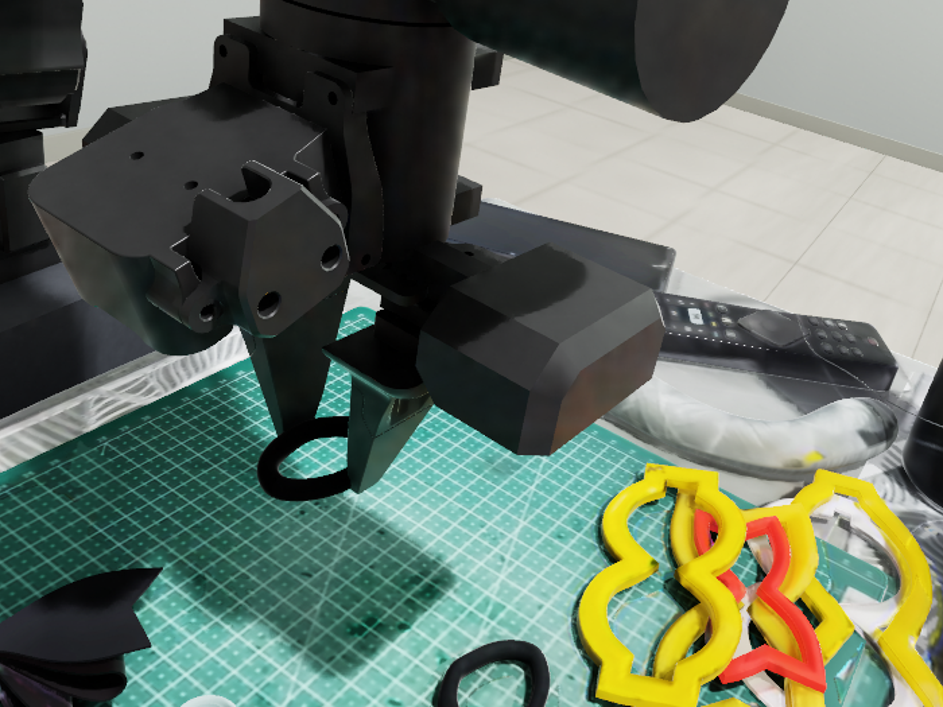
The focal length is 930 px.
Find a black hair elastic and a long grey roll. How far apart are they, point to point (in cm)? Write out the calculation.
Black hair elastic: at (298, 485), depth ≈ 29.0 cm
Long grey roll: at (869, 427), depth ≈ 44.5 cm
Offset across the image ≈ 23.5 cm
Depth offset = 44.5 − 29.0 = 15.5 cm
Distance = √(offset across the image² + depth offset²) = √(23.5² + 15.5²) = 28.2 cm
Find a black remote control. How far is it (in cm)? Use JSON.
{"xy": [759, 341], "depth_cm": 51.6}
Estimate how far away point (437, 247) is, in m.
0.258
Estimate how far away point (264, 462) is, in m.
0.297
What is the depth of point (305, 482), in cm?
29.2
